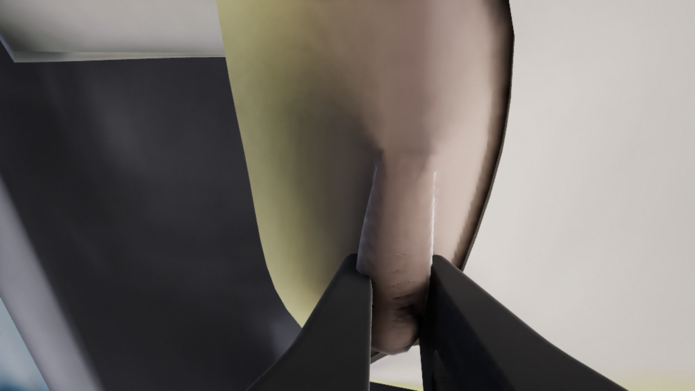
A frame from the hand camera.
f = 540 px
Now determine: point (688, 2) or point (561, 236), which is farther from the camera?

point (561, 236)

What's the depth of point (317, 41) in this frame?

7.9 cm

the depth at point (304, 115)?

8.4 cm

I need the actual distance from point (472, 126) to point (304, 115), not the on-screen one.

2.6 cm

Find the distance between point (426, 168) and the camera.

7.2 cm

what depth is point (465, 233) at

8.7 cm

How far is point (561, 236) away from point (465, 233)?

1.9 cm

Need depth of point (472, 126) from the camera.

7.6 cm

